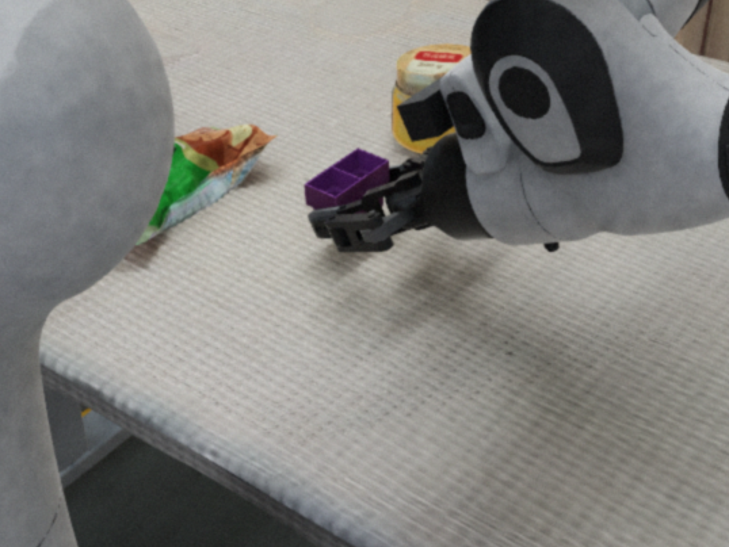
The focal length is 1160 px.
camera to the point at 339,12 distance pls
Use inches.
50.5
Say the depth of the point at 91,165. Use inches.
12.3
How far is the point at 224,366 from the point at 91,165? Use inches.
18.7
